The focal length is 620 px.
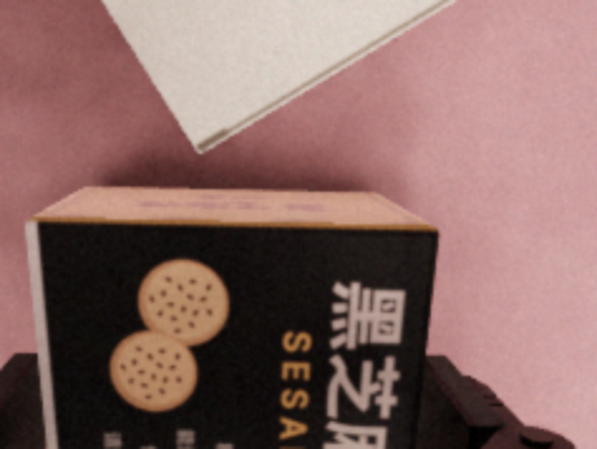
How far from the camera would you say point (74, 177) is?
0.17 m

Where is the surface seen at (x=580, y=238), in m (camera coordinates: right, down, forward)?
(0.076, 0.005, 0.187)

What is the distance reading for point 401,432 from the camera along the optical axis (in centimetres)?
13.3

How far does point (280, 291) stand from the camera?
4.88 inches

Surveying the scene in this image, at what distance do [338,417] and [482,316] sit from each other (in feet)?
0.24

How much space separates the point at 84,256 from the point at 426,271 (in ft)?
0.22

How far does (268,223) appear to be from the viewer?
12.3 centimetres

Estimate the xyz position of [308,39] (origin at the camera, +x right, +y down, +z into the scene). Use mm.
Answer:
(1, -33, 121)

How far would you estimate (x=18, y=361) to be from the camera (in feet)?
0.42

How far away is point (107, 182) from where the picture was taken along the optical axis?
16.8 centimetres

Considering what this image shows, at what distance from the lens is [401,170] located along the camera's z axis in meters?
0.18

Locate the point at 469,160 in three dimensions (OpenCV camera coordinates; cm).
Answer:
(4.4, -1.6, 17.9)

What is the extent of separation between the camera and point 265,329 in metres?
0.12

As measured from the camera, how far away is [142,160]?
0.17 metres
